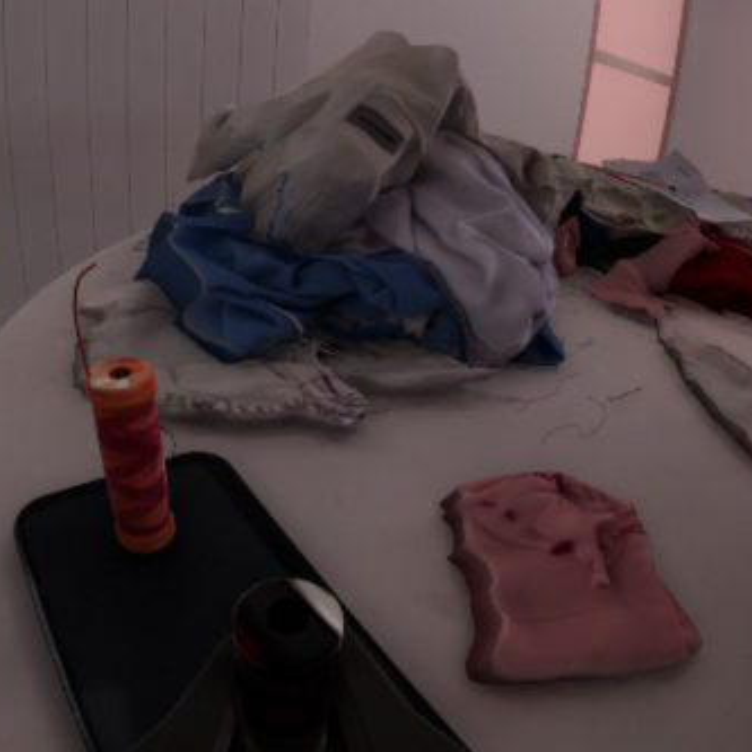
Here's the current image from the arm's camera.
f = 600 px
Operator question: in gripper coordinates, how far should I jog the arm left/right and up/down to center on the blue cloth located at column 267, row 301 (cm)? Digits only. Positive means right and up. (-1.0, 2.8)
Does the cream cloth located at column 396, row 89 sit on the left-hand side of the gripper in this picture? Nope.
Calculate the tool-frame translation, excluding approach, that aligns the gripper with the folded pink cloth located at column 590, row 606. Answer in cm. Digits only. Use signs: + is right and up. (9.3, -3.4)
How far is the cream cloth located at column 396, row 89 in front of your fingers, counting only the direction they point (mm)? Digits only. 279
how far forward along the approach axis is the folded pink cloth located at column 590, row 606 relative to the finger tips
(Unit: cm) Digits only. 4.5
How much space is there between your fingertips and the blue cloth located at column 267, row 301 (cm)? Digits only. 19.8
